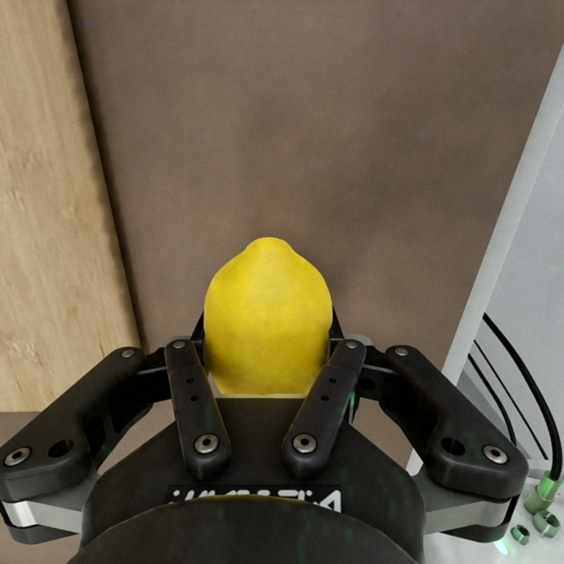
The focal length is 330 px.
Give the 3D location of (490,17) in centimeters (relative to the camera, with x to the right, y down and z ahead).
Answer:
(10.3, -13.1, 16.5)

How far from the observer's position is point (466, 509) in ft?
0.279

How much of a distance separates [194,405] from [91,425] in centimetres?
4.5

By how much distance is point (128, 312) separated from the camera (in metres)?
0.219

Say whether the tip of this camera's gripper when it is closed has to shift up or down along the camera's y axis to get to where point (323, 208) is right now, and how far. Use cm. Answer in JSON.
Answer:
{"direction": "up", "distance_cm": 6.5}

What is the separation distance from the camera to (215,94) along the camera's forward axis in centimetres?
17.9

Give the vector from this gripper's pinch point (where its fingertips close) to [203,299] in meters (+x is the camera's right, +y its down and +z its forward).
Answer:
(-0.047, -0.008, 0.041)

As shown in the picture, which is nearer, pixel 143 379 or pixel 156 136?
pixel 143 379

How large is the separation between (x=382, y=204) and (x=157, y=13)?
154mm

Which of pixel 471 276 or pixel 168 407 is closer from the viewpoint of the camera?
pixel 471 276

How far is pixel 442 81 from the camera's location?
0.578 feet

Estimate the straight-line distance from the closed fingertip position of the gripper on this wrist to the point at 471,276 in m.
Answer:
0.138

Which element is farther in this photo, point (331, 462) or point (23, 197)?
point (23, 197)

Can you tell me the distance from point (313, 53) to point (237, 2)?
0.043 meters

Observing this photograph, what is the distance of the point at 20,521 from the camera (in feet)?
0.286

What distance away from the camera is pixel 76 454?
87 millimetres

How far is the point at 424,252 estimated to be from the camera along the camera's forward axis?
8.38 inches

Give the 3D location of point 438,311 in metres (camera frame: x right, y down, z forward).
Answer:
(0.108, 0.020, 0.229)

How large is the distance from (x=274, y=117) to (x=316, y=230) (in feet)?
0.224

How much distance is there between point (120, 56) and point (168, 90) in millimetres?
28

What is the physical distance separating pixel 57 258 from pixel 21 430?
0.134 meters

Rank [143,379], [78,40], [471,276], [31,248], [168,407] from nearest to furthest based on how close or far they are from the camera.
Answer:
1. [143,379]
2. [78,40]
3. [31,248]
4. [471,276]
5. [168,407]

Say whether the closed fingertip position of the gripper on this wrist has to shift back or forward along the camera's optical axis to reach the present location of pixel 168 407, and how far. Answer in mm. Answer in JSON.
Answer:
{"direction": "forward", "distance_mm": 78}

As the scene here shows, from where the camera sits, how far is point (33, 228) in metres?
0.193

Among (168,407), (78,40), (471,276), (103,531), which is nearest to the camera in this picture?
(103,531)

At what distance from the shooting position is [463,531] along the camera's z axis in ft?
0.296

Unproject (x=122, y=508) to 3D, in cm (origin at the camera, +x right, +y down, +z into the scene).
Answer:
(-3.7, 5.2, 7.7)
